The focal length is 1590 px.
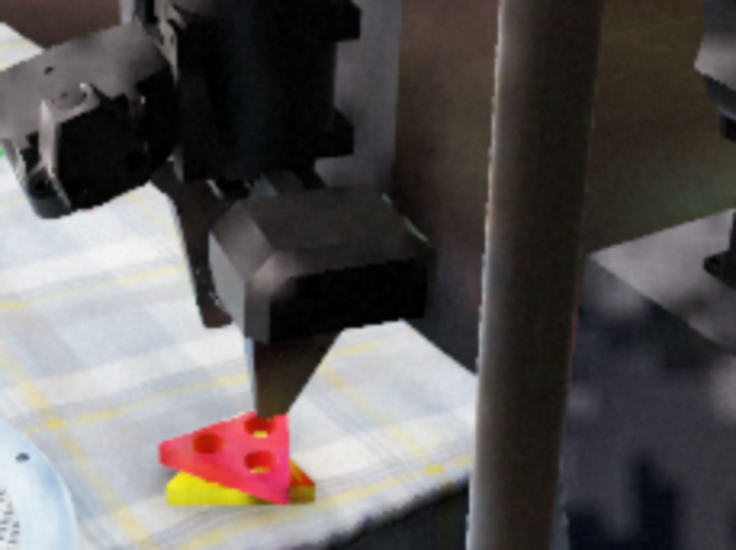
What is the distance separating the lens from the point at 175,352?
663mm

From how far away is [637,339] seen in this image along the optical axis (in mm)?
736

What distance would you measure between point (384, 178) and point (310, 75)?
0.641 m

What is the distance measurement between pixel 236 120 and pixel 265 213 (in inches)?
1.64

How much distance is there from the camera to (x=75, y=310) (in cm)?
68.8

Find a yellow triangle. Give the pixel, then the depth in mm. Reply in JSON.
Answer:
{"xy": [197, 493], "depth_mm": 574}

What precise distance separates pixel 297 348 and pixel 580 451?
29.5 centimetres

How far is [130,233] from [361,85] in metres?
0.385

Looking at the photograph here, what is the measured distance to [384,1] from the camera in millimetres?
1081

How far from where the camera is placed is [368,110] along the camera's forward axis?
111.5cm

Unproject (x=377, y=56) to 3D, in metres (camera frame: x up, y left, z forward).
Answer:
(0.149, -0.007, 1.098)

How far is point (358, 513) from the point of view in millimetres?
577

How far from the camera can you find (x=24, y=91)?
1.672 feet

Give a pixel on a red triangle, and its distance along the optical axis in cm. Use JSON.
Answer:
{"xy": [249, 432], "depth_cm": 60.0}

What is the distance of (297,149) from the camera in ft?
1.710

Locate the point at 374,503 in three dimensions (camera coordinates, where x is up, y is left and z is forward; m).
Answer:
(-0.084, -0.002, 0.582)
